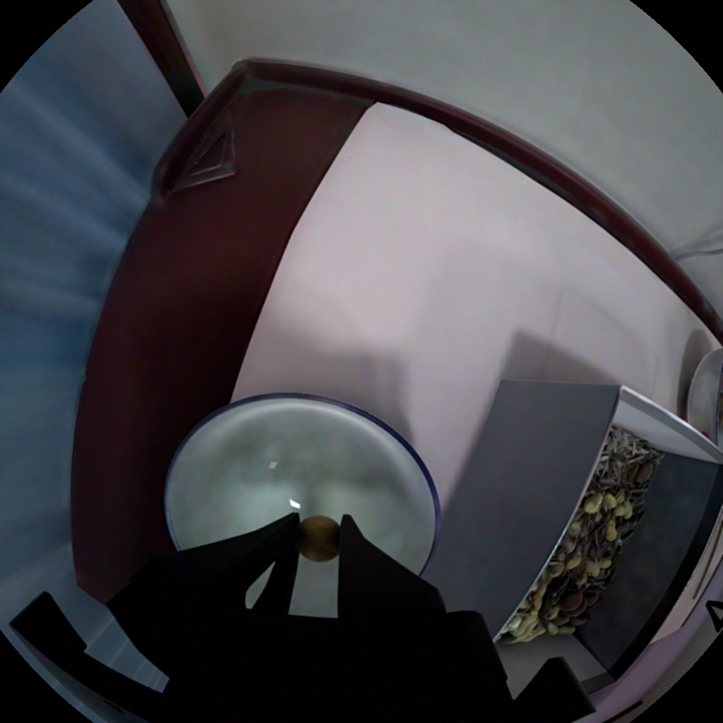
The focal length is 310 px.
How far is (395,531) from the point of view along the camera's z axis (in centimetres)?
16.4

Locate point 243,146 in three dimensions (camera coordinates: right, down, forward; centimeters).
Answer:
(-9.7, -17.7, 20.0)

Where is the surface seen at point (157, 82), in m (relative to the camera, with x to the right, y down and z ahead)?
(-0.150, -0.205, 0.124)

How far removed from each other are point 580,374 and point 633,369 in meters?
0.082

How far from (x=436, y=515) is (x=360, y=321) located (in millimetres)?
127

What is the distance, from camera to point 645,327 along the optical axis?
22.1cm

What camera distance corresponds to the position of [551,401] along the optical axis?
0.464 ft

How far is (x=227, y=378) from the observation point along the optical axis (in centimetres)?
19.7

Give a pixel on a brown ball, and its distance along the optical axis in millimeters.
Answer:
(315,531), 101 millimeters

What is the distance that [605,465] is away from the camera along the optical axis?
0.178 m

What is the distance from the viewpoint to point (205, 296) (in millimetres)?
197

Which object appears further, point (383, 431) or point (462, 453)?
point (462, 453)

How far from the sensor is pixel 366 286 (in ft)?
0.665

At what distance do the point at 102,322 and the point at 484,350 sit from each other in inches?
11.81

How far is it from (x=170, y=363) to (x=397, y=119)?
0.266m

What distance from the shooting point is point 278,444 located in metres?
0.183

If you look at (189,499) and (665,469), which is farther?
(665,469)

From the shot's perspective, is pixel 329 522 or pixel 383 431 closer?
pixel 329 522
